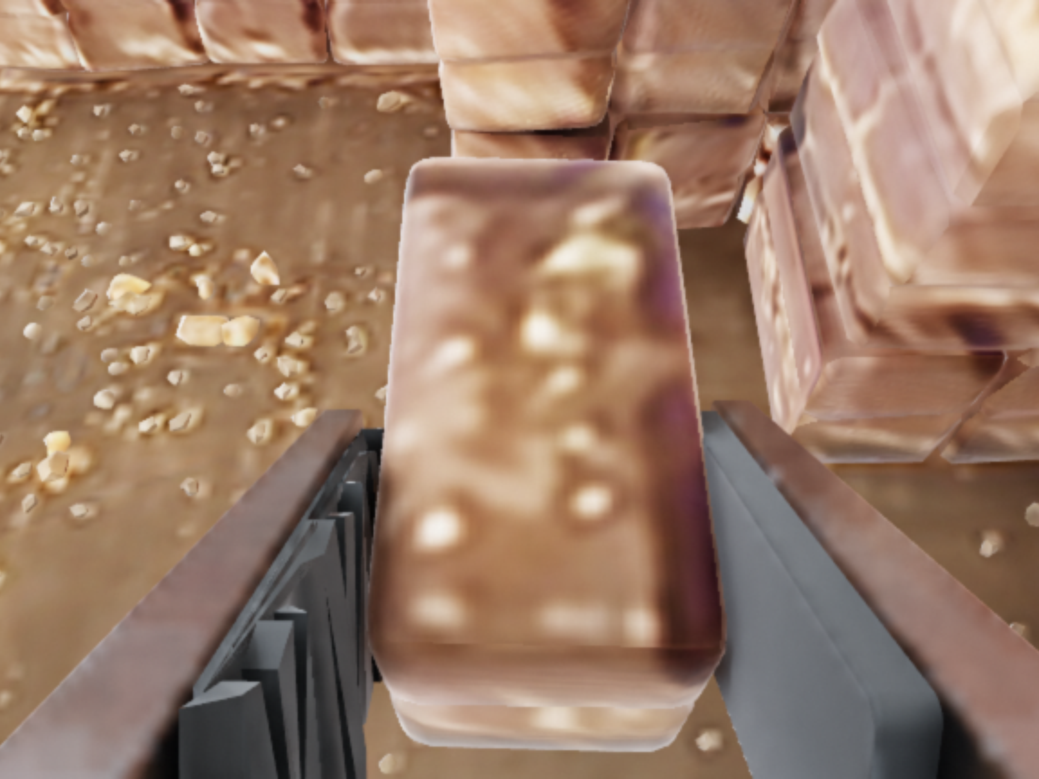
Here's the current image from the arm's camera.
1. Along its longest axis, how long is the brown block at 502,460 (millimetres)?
It measures roughly 60 millimeters.
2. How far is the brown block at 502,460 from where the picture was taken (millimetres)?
Looks like 72 millimeters.
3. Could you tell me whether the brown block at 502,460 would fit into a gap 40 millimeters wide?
Yes.
